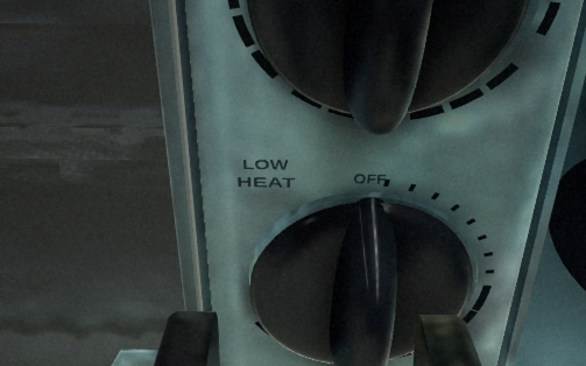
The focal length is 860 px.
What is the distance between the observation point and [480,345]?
0.517 ft

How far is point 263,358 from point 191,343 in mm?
49

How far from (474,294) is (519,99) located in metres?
0.040

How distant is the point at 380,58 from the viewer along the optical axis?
0.100m

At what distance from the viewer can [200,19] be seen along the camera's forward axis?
0.384 ft

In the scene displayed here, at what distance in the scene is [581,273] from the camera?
0.695 ft

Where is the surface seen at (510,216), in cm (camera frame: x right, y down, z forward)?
(3.5, 0.5, 13.8)

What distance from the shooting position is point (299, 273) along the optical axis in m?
0.140

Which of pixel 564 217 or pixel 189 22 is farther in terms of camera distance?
pixel 564 217

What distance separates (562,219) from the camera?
227mm

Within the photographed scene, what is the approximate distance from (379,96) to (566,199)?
146 mm

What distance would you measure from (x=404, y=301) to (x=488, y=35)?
0.050m

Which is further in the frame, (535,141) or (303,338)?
(303,338)

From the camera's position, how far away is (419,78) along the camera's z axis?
11.7 centimetres

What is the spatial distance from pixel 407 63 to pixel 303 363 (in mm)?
80

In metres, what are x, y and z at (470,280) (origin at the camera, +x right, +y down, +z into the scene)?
(0.029, 0.016, 0.143)

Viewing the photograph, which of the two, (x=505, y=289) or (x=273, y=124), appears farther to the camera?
(x=505, y=289)

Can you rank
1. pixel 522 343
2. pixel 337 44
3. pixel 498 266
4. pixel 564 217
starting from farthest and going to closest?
1. pixel 564 217
2. pixel 522 343
3. pixel 498 266
4. pixel 337 44

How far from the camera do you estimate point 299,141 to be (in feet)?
0.425

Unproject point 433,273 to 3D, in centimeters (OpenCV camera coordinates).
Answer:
(2.3, 1.5, 14.0)

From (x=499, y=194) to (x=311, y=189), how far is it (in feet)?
0.096

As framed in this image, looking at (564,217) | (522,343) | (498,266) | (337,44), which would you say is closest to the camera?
(337,44)

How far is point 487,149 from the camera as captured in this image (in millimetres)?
130
